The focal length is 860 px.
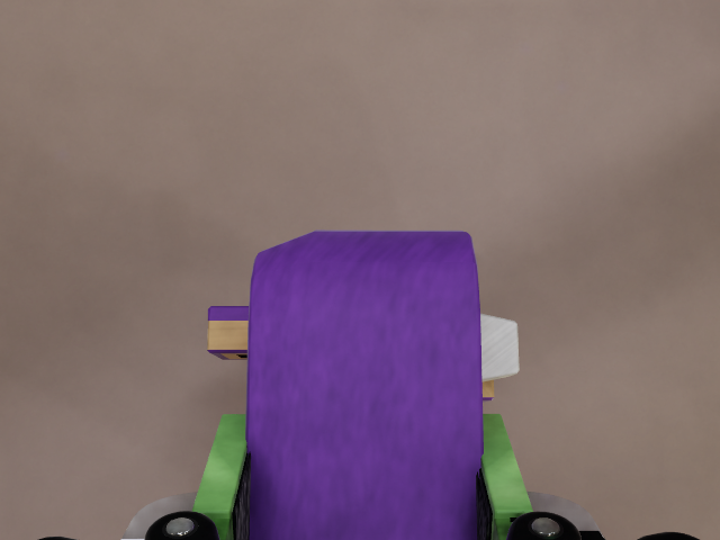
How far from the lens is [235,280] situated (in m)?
0.452

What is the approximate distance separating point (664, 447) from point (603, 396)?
0.039 metres

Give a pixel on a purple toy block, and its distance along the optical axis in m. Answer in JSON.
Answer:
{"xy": [402, 459], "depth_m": 0.166}

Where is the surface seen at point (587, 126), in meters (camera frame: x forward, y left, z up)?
(0.469, -0.124, 0.078)

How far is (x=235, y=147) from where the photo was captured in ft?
1.526

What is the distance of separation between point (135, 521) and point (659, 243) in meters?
0.369

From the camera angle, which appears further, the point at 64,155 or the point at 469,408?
the point at 64,155

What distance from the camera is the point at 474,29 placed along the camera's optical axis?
18.84 inches

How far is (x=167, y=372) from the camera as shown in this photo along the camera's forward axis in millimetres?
443

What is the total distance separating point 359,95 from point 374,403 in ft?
1.073

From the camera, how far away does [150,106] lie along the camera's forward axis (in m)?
0.469

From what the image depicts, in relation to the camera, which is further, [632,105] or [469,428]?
[632,105]

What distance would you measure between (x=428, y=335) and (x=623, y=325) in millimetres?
306

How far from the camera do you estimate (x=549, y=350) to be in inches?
17.60

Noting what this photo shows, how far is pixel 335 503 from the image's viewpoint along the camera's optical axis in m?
0.164

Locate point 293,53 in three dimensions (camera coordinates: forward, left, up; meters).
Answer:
(0.475, 0.037, 0.120)

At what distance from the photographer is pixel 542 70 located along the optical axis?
0.475 m

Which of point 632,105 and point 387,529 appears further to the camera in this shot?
point 632,105
